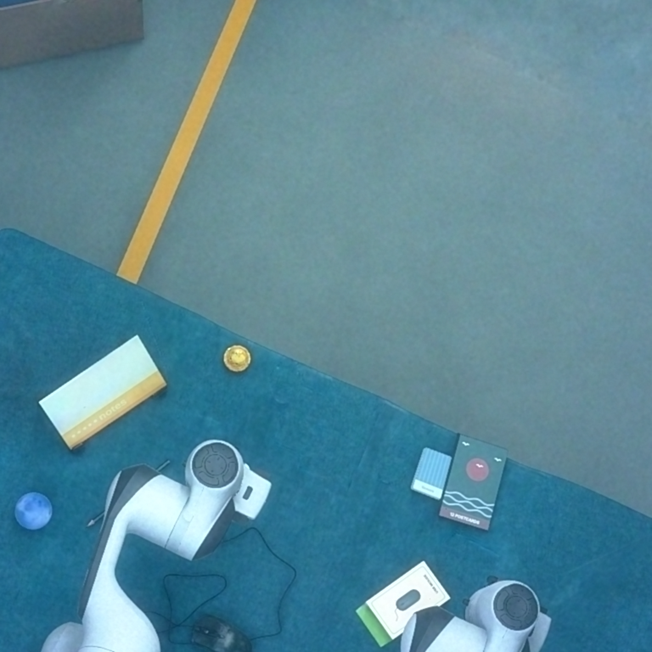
(1) Depth to the blue ball at x=32, y=511, please. Report lengths in feet. Round it.
Solution: 10 ft.
(2) what's the real distance the blue ball at x=32, y=511 to point x=210, y=464
Report lengths in feet. Round it.
Solution: 2 ft.
(3) distance from camera to the black mouse at x=227, y=635? Report lengths in feet. Round it.
Solution: 10 ft.
(4) Tell me which of point x=98, y=564 and point x=553, y=486 is more distant from the lens.
Solution: Point x=553, y=486.
(5) What's the distance to point x=478, y=581 from the camera position? Report lengths in feet. Round it.
Solution: 10 ft.
(6) Depth of point x=361, y=310 from the viewer? Report lengths in feet. Round it.
Solution: 13 ft.
(7) Given point x=59, y=533 and point x=210, y=464, return the one farther from the camera.
Solution: Point x=59, y=533.
(8) Estimate how far from the lens point x=260, y=425 is. Report lengths in feet. Round it.
Solution: 10 ft.
